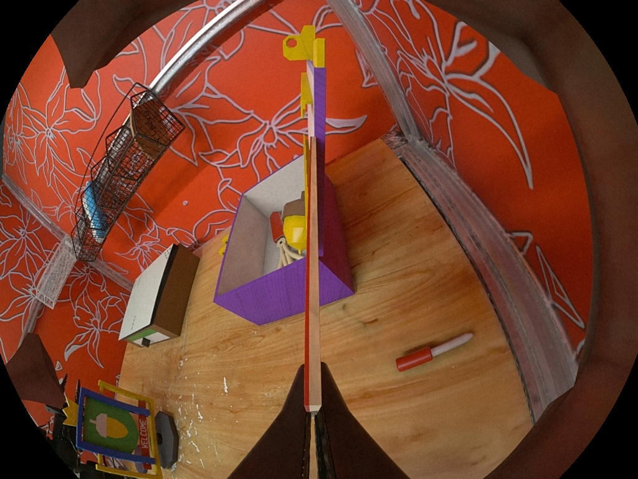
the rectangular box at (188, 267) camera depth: 22.1 inches
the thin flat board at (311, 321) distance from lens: 2.1 inches
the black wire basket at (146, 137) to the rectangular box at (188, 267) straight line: 14.9 inches
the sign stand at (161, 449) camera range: 9.7 inches
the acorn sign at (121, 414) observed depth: 9.3 inches
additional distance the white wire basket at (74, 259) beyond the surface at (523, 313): 13.3 inches
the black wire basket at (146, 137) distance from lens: 10.9 inches
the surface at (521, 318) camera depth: 6.6 inches
